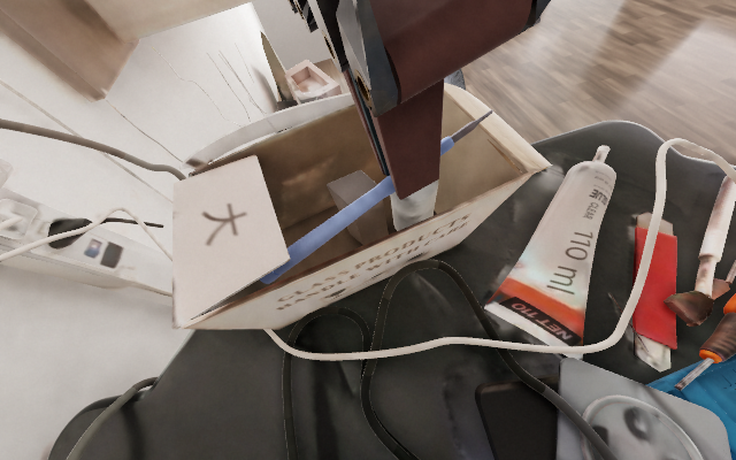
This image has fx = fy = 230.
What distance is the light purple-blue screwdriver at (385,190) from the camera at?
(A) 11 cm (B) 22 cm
A
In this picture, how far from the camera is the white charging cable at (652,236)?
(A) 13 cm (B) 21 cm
A
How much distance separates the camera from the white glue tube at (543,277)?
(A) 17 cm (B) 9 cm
A
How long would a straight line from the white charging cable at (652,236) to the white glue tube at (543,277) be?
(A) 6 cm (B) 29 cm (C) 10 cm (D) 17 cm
A
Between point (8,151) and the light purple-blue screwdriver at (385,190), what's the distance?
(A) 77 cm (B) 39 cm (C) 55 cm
B
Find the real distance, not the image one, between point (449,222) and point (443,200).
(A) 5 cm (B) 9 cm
B
